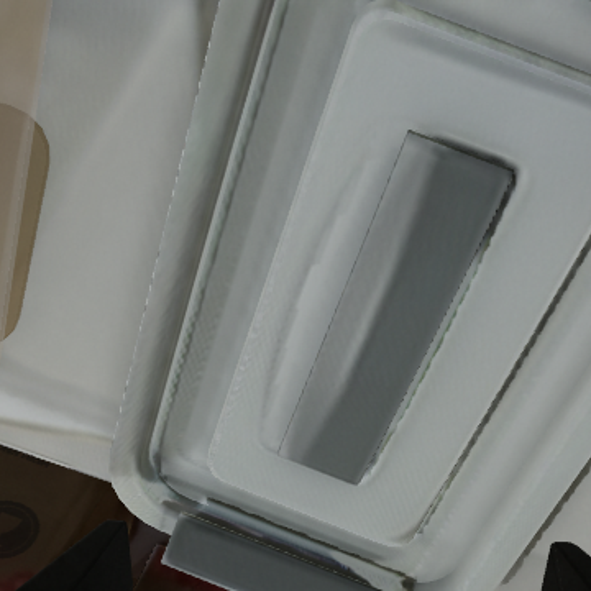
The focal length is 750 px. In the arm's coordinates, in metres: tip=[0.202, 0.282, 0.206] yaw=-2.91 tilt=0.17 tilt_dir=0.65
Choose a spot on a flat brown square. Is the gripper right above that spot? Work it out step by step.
Flat brown square: at (36, 194)
Spot straight below the gripper: (406, 230)
Offset right in the image ≈ -0.122 m
Offset up in the image ≈ -0.007 m, after correcting for the viewing angle (in raw pixels, the point is above the landing spot)
Image right, in the arm's axes = (cos(yaw), sin(yaw)) = (cos(-2.91), sin(-2.91)) = (-0.973, -0.230)
Image up, in the arm's axes = (-sin(yaw), cos(yaw)) = (0.230, -0.973)
Move = offset right × image right + offset up × image up = -0.122 × (-0.973, -0.230) + (-0.007) × (0.230, -0.973) = (0.117, 0.035) m
Goal = tip + move = (0.202, 0.282) + (0.117, 0.035) = (0.319, 0.317) m
Distance to move = √(0.117² + 0.035²) = 0.122 m
Lined up (within 0.02 m)? 0.122 ≥ 0.02, so no
